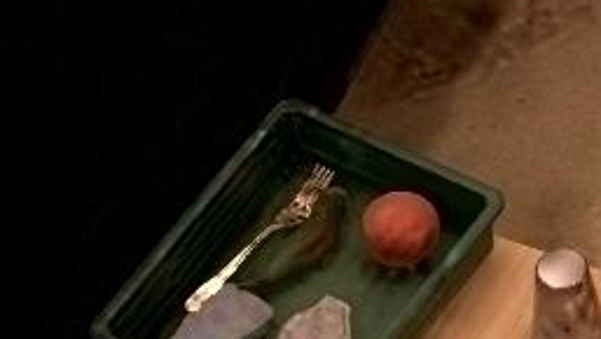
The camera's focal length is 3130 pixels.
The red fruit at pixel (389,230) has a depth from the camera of 2.96m.
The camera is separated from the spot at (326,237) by 3.01m.
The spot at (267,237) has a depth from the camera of 3.06m.
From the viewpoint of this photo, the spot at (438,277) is 2.90m away.
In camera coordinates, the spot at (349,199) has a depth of 3.07m.
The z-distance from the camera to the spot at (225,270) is 3.02m.
